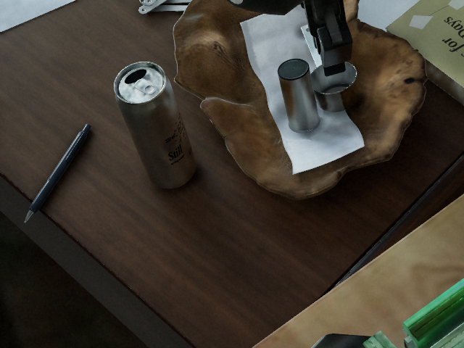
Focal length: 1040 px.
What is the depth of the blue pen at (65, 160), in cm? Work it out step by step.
Physical size ≈ 13.9 cm
Endpoints: (24, 223), (90, 124)
Size in pixels = √((90 − 24)² + (223 − 124)²) = 119 px
Distance = focal length × physical size / size in pixels = 1040 × 13.9 / 119 = 121.5 cm
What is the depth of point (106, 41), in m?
1.265
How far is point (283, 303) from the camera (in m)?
1.030
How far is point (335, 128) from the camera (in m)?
1.101
